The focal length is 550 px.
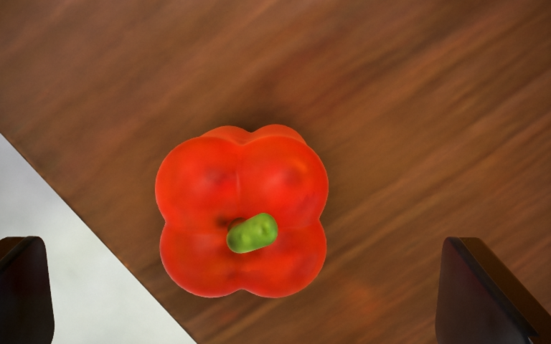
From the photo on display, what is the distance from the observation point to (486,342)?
0.08 meters

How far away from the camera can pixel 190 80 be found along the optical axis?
0.18 metres

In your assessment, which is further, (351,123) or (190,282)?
(351,123)

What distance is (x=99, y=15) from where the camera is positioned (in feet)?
0.58

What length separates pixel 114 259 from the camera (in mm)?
1027

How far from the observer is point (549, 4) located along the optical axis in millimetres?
178

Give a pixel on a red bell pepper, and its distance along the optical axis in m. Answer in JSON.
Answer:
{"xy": [264, 211], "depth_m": 0.135}

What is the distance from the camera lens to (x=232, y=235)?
12.5cm

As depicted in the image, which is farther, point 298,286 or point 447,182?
point 447,182

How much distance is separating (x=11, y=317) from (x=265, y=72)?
11.6 centimetres

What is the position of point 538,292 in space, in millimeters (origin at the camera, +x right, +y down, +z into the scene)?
(98, 45, 206)

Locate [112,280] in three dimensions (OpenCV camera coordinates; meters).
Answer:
(-0.305, 0.204, 1.039)

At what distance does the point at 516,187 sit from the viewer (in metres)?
0.20

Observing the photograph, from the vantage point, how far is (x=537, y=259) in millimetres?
202

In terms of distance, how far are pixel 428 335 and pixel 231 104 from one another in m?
0.12

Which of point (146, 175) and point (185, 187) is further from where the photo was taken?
point (146, 175)

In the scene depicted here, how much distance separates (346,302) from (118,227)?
0.288 ft
